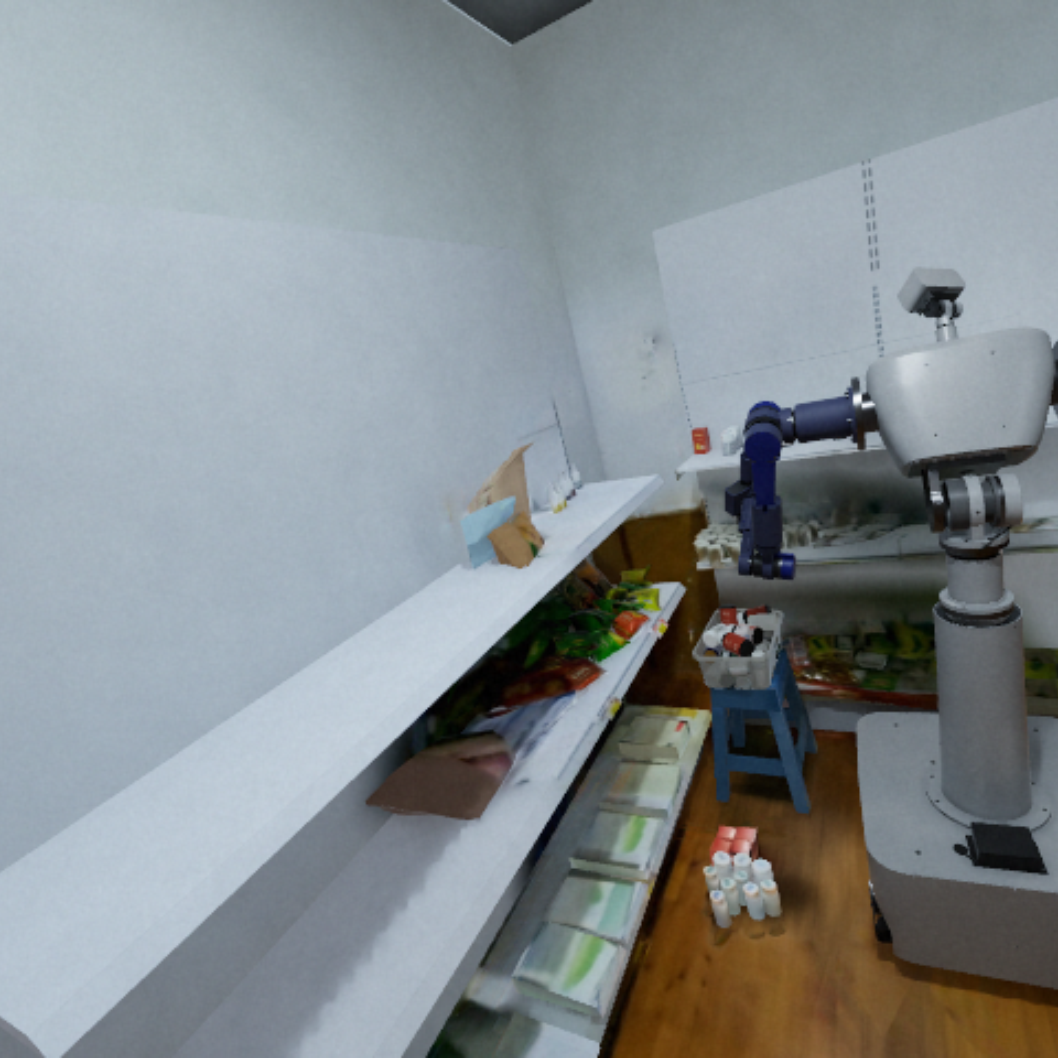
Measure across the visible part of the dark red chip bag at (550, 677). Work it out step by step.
Physical size ≈ 27.9 cm
Edges: (504, 687), (601, 666)
Size in the image = √((601 − 504)² + (687 − 666)²) = 99 px
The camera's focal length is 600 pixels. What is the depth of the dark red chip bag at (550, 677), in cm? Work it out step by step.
Depth = focal length × physical size / size in the image = 600 × 27.9 / 99 = 169.1 cm
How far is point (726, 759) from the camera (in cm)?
199.8
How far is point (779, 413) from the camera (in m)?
1.43
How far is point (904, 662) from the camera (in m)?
2.25
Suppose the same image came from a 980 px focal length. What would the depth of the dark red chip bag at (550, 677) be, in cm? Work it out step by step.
Depth = focal length × physical size / size in the image = 980 × 27.9 / 99 = 276.2 cm
